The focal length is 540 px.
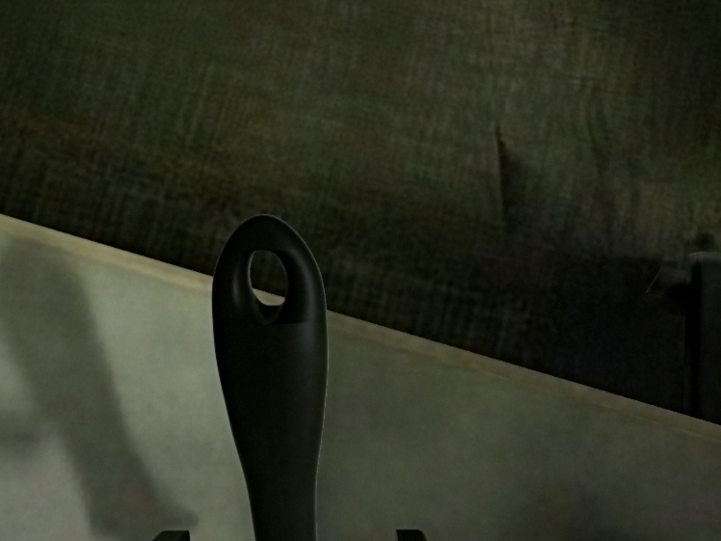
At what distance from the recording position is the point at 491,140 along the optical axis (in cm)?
73.5

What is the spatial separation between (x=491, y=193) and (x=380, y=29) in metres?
0.276

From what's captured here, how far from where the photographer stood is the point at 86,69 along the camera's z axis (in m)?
0.730

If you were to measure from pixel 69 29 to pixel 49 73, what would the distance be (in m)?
0.070

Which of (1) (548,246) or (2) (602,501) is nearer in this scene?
(2) (602,501)

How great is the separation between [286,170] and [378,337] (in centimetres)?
50.3

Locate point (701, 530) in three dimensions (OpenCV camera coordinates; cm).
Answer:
(15.7, 12.0, 25.5)

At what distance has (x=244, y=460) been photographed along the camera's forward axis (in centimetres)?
16.2

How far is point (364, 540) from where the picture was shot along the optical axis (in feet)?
0.819

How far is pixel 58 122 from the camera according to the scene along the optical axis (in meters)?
0.720

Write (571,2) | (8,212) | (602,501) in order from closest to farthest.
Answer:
(602,501) < (8,212) < (571,2)

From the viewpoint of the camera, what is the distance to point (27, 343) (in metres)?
0.255

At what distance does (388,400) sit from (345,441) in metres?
0.028

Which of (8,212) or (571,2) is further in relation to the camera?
(571,2)

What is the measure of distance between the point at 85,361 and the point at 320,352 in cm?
15.7

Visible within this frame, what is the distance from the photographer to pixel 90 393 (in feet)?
0.831

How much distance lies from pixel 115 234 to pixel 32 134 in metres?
0.184

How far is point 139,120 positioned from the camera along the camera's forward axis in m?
0.724

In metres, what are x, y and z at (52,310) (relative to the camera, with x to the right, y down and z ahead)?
(-0.151, 0.019, 0.257)

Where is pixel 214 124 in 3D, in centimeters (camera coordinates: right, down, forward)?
(-20.0, -19.9, 72.6)

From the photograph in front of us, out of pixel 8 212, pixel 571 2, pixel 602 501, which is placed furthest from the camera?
pixel 571 2

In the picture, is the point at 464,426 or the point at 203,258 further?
the point at 203,258

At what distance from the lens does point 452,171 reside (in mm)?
729
